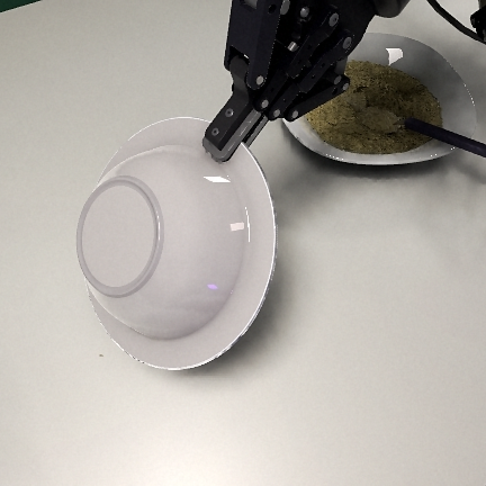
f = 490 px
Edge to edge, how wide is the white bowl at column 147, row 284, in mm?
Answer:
124 mm
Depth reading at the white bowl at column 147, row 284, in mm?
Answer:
273 mm
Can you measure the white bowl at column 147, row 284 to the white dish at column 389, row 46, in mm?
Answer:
455 mm
